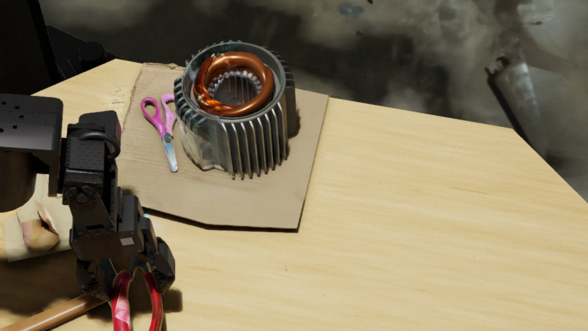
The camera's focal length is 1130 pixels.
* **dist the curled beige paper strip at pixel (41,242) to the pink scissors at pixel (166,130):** 0.24 m.
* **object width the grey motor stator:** 0.17 m.
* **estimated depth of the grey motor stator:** 1.63 m.
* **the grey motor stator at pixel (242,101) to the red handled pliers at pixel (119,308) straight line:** 0.37 m.
